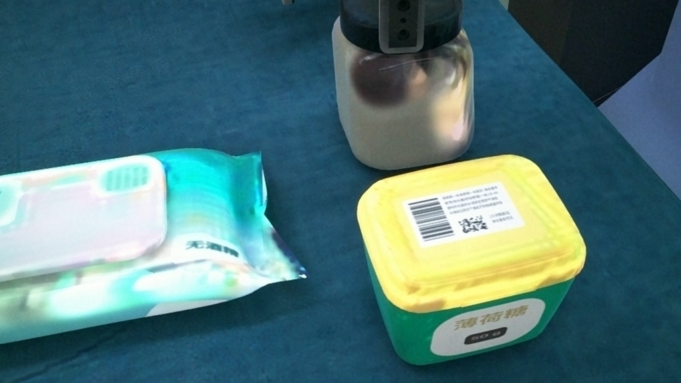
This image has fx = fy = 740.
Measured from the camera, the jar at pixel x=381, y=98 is 39.8 cm away.
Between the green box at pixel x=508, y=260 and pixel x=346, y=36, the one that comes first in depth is the green box at pixel x=508, y=260.
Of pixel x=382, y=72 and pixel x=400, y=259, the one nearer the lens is pixel x=400, y=259.
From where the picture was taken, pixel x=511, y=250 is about 30.9 cm away.
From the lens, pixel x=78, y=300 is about 34.5 cm away.
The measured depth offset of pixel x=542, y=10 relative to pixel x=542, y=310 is 47.0 cm.
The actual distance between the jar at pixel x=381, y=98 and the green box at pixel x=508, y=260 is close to 13.1 cm.
